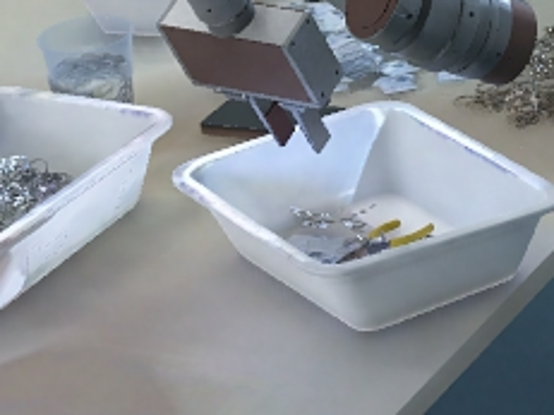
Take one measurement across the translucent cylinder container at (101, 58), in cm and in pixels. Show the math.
True size: about 9.1 cm
Edges: (43, 59), (133, 59)
Size in the image = 133 - 43 = 90 px
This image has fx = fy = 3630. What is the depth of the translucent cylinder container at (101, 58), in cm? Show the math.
Depth = focal length * true size / size in the image = 3630 * 9.1 / 90 = 367.0 cm
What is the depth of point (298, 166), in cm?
346.9
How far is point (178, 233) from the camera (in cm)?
348.9
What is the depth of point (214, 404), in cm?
314.5
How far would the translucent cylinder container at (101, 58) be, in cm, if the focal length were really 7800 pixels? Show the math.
Depth = focal length * true size / size in the image = 7800 * 9.1 / 90 = 788.7 cm
